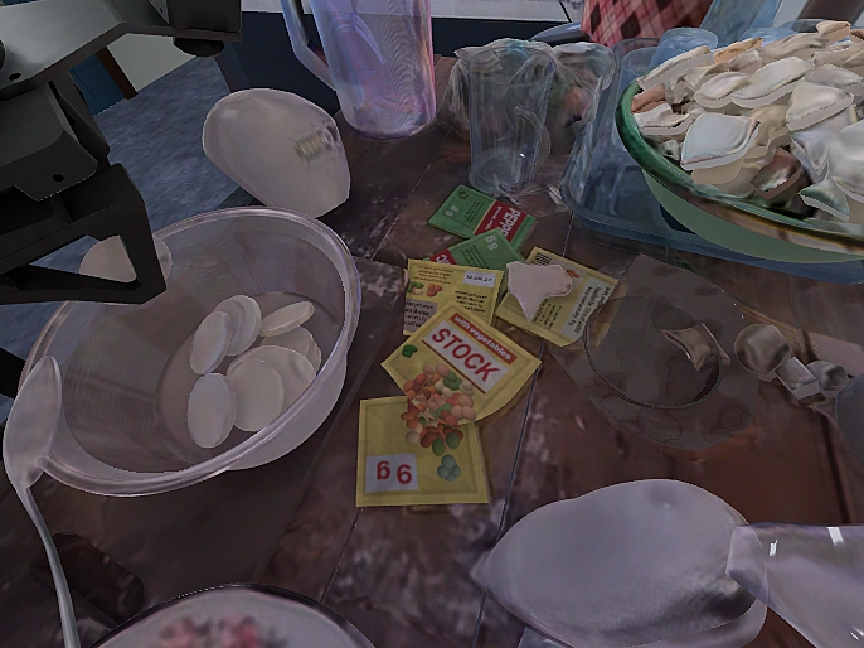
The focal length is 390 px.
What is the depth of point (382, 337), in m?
0.306
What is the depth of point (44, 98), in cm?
11.5
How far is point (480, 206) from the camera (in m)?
0.394
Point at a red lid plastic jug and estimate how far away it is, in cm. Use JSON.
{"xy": [380, 61], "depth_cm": 41.0}
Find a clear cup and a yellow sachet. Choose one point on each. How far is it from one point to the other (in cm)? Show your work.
Clear cup: at (498, 146), depth ≈ 36.1 cm
Yellow sachet: at (447, 280), depth ≈ 33.5 cm
Difference in the image plane ≈ 13.3 cm
Depth difference = 36.1 - 33.5 = 2.6 cm
Straight-line distance = √(difference in the image plane² + depth difference²) = √(13.3² + 2.6²) = 13.6 cm
